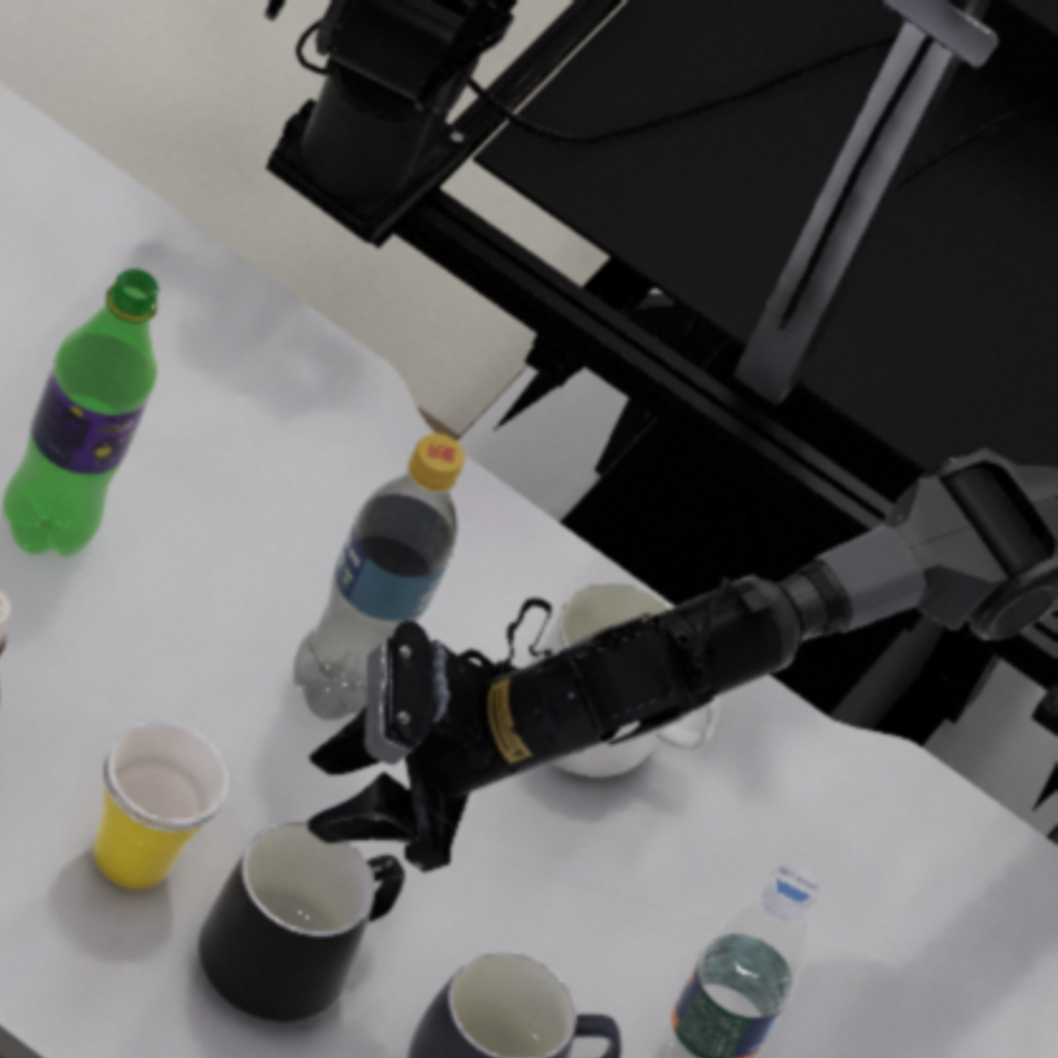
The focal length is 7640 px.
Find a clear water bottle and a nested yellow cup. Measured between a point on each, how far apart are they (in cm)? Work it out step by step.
Clear water bottle: at (707, 1013), depth ~ 455.4 cm
Nested yellow cup: at (158, 753), depth ~ 457.3 cm
Gap across the image ~ 36.2 cm
Depth gap = 457.3 - 455.4 = 1.9 cm
Total distance = sqrt(gap across the image**2 + depth gap**2) = sqrt(36.2**2 + 1.9**2) = 36.2 cm
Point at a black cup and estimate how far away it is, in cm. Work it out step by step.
Pixel: (327, 899)
Opposite edges: (226, 881), (356, 957)
Apparent span = sqrt((356 - 226)**2 + (957 - 881)**2) = 151 px
Physical span ~ 9.1 cm
Distance from the camera = focal length * physical span / apparent span = 7640 * 9.1 / 151 = 460.4 cm
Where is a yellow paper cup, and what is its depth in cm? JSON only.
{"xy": [137, 859], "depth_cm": 456.3}
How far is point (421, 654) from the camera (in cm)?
438.9
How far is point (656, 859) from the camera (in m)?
4.70
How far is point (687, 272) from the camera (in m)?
4.99
